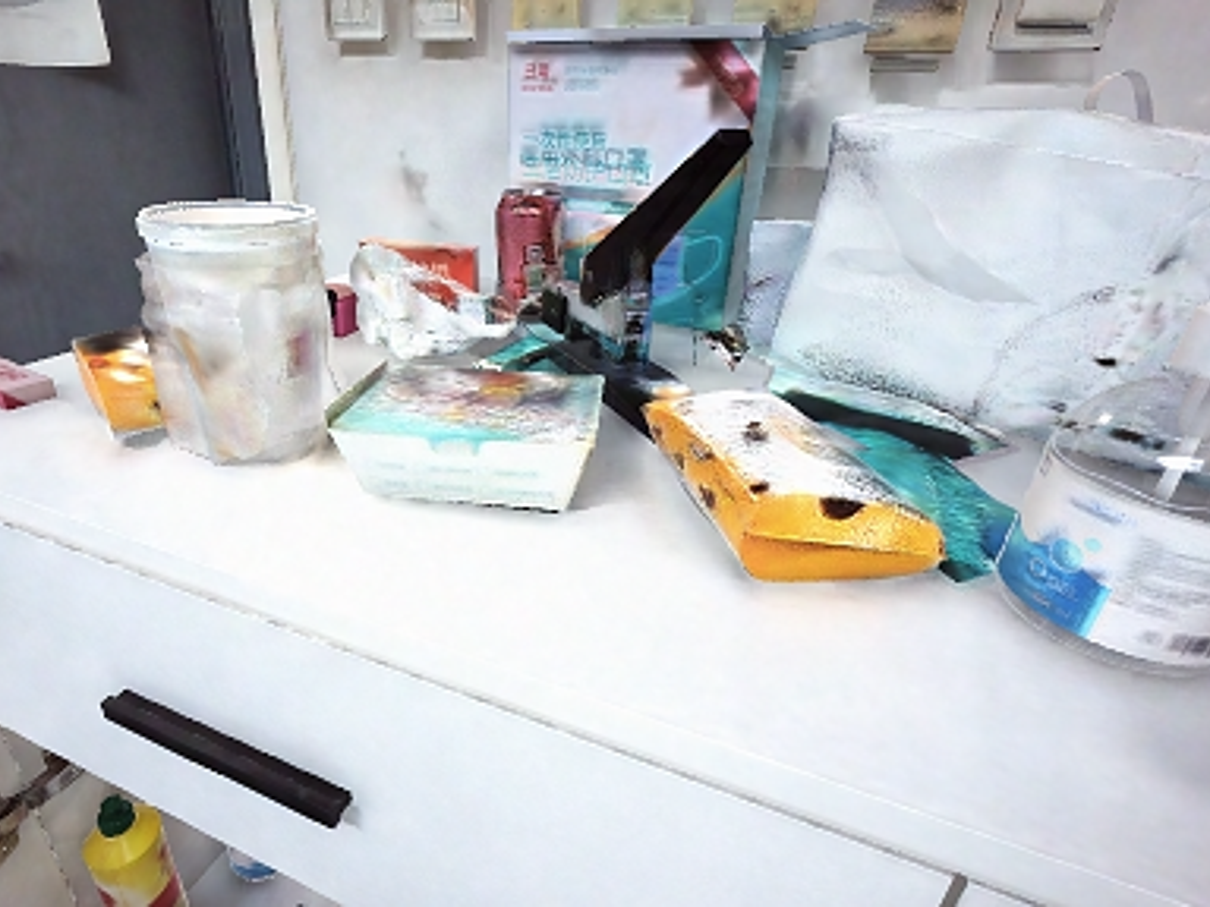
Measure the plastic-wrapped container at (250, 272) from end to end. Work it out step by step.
Real size ≈ 14.7 cm
Edges: (217, 201), (264, 468)
Size in pixels = √((264 − 217)² + (468 − 201)²) = 271 px
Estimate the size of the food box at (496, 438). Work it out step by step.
Real size ≈ 13.2 cm
Edges: (324, 426), (595, 445)
Size in pixels = √((595 − 324)² + (445 − 426)²) = 272 px
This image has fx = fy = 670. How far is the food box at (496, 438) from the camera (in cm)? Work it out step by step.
Distance from the camera = focal length × real size ÷ size in pixels = 670 × 13.2 ÷ 272 = 32.5 cm
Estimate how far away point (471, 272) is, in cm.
72.5
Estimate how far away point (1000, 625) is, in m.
0.273
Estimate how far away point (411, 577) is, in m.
0.287
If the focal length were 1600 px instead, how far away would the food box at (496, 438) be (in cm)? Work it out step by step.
Distance from the camera = focal length × real size ÷ size in pixels = 1600 × 13.2 ÷ 272 = 77.6 cm
